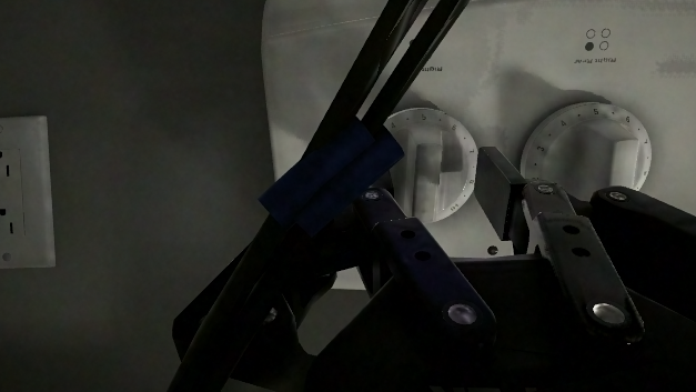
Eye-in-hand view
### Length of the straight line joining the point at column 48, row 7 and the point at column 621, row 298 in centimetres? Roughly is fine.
Roughly 40 centimeters in a straight line.

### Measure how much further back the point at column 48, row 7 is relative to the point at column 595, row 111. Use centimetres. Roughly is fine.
About 14 centimeters further away.

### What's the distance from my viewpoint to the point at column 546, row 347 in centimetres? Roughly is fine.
The point at column 546, row 347 sits about 8 centimeters away.

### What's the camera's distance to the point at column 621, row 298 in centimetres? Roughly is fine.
8 centimeters, roughly.

